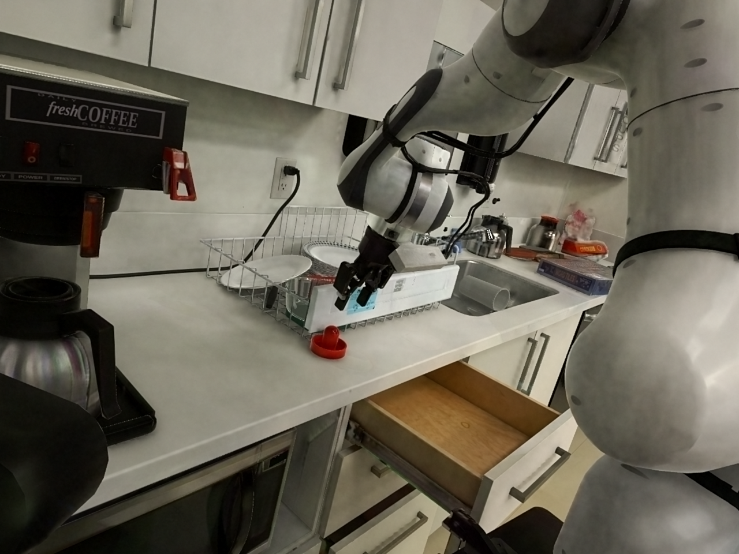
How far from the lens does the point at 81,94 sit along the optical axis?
515 mm

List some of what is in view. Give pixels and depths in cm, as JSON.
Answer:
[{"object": "white wire dish rack", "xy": [389, 298], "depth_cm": 122.7}, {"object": "translucent container", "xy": [499, 295], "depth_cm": 211.9}]

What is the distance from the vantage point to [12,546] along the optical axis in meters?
0.100

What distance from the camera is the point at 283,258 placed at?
1409 mm

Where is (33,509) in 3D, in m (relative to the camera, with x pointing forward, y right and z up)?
(0.101, -0.066, -0.046)

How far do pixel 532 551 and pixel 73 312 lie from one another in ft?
2.222

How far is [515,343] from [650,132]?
1306mm

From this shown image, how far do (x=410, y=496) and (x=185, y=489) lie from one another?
0.705 metres

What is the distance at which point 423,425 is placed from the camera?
118.2cm

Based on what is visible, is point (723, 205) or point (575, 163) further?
point (575, 163)

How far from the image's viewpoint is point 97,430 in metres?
0.127

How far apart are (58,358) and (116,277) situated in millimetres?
607

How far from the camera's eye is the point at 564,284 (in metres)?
2.145

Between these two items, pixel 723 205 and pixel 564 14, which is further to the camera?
pixel 564 14

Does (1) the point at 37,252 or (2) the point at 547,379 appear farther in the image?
(2) the point at 547,379

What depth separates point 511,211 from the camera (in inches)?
104.87

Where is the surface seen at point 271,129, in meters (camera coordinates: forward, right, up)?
(1.375, -0.264, 0.395)

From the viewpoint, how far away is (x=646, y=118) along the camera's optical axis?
376 millimetres
